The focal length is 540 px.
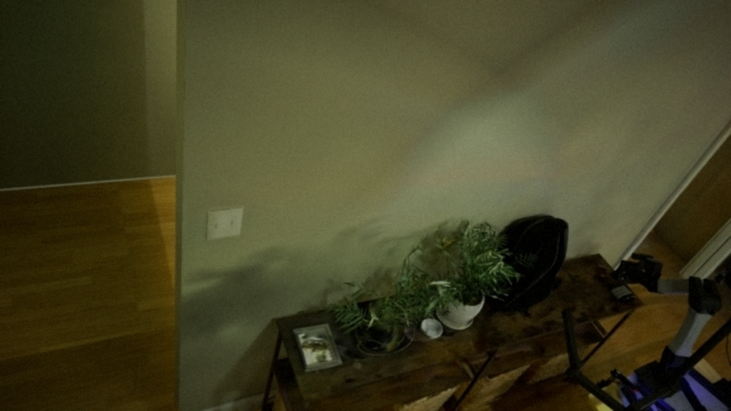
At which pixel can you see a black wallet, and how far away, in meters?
[619, 290], 2.684 meters

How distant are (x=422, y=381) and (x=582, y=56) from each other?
1.500 m

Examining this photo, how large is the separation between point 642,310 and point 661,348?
307 mm

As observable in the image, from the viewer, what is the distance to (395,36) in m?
1.448

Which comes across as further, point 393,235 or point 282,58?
point 393,235

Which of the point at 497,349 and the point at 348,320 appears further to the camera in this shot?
the point at 497,349

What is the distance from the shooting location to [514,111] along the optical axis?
185.9cm

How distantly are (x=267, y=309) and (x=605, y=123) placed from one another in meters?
1.501

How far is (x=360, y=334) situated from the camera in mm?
2159

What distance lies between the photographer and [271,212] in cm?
172.5

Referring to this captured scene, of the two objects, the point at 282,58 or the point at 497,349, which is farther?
the point at 497,349

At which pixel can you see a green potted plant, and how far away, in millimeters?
(464,300), 2165 millimeters

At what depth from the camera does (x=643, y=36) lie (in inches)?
73.17

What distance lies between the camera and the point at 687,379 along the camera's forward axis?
87.60 inches

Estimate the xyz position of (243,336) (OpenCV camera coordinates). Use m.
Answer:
(-0.484, 0.518, 2.146)

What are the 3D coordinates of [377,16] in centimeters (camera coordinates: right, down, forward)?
(3.2, -48.3, 138.2)

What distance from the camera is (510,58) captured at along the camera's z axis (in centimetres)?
167.4

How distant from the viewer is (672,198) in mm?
2859

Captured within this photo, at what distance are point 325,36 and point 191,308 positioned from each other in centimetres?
107.8
